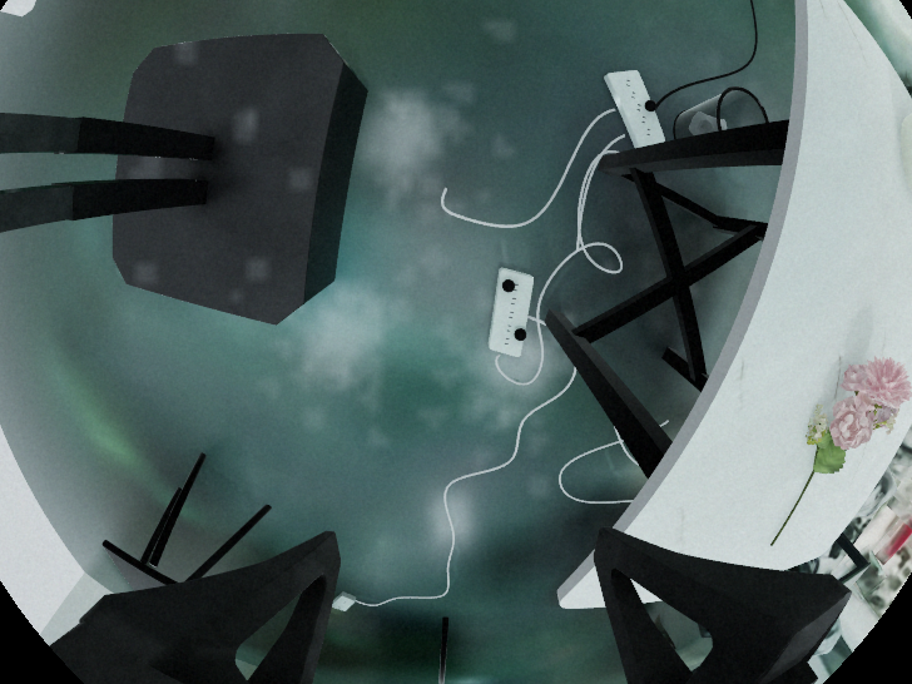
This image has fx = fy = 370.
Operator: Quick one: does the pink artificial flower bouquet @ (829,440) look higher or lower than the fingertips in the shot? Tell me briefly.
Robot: The pink artificial flower bouquet @ (829,440) is higher in the shot.
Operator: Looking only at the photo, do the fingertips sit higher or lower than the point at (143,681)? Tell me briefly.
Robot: The fingertips are higher in the photo.
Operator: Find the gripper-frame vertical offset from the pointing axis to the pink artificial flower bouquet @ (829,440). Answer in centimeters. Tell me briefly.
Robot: It's 7.8 cm down in the gripper's frame.
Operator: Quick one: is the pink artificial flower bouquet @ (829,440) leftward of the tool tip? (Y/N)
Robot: N
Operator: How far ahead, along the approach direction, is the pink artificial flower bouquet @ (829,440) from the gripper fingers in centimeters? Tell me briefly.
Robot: Something like 12.0 cm.
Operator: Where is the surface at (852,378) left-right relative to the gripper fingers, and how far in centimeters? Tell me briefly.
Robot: That's 38.3 cm right.
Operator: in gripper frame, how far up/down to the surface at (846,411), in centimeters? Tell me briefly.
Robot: The gripper should go 3.8 cm down.
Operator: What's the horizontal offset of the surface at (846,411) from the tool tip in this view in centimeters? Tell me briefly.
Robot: 37.3 cm right, roughly.
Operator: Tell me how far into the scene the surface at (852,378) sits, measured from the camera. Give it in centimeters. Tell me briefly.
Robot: The surface at (852,378) sits about 20.0 cm away.
